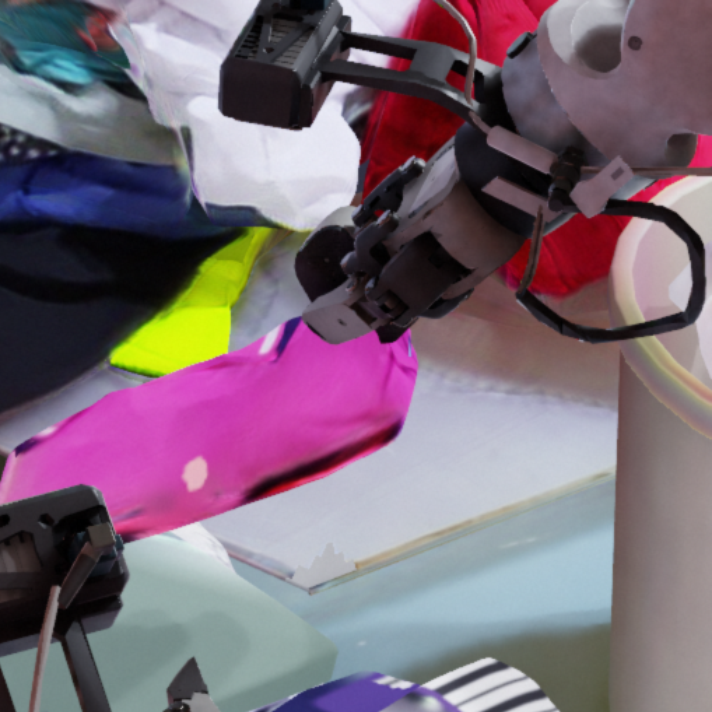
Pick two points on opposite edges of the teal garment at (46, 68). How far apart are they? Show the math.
True size ≈ 3.0 cm
Opposite edges: (40, 89), (55, 45)
Apparent size = sqrt((55 - 40)^2 + (89 - 45)^2) = 46 px
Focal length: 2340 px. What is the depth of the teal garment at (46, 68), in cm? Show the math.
Depth = focal length * true size / apparent size = 2340 * 3.0 / 46 = 152.6 cm
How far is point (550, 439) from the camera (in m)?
1.456
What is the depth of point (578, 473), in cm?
143.0
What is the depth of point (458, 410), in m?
1.479
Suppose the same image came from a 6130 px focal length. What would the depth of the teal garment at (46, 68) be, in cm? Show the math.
Depth = focal length * true size / apparent size = 6130 * 3.0 / 46 = 399.8 cm
